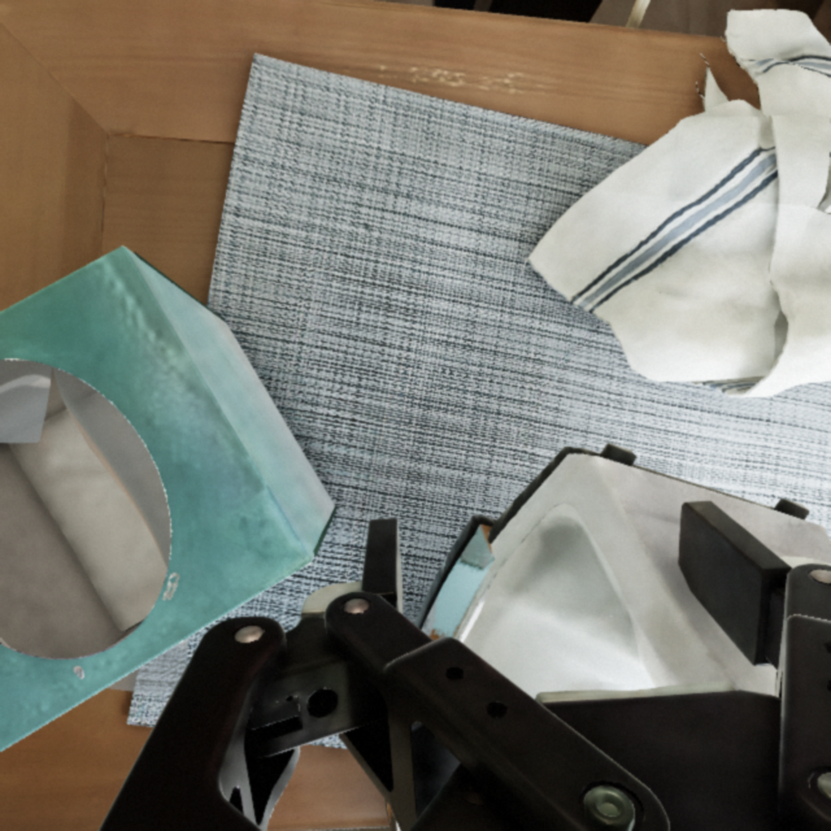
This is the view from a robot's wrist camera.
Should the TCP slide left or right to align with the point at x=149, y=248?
left

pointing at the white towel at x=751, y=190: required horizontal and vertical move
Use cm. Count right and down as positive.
[12.8, -9.8]

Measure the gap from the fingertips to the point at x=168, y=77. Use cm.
28.9

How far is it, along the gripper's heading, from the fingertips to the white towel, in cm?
15.6

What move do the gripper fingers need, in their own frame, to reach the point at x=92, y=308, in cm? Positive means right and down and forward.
[-12.2, -5.6, 2.7]

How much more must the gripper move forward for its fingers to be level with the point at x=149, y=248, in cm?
16.9

